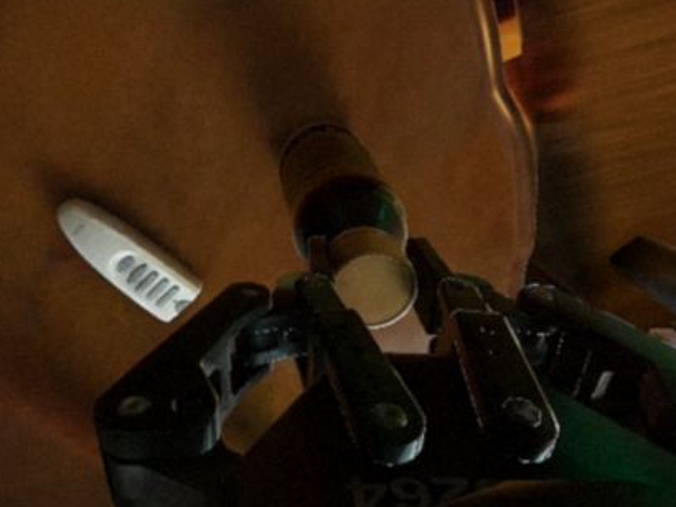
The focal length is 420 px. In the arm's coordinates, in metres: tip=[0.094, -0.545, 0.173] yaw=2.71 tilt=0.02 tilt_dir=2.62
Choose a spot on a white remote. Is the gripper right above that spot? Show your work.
White remote: pixel (104, 230)
Where the gripper would land: (319, 161)
Offset right in the image ≈ -0.173 m
Offset up in the image ≈ -0.051 m
Image right, in the arm's axes = (cos(yaw), sin(yaw)) = (cos(2.71), sin(2.71)) = (-0.908, 0.418)
Image up, in the arm's axes = (-sin(yaw), cos(yaw)) = (-0.418, -0.908)
Move = offset right × image right + offset up × image up = -0.173 × (-0.908, 0.418) + (-0.051) × (-0.418, -0.908) = (0.178, -0.026) m
Target = tip + move = (0.094, -0.545) + (0.178, -0.026) = (0.272, -0.571) m
Distance to move = √(0.178² + (-0.026)²) = 0.180 m
Lined up (within 0.02 m)? 0.180 ≥ 0.02, so no
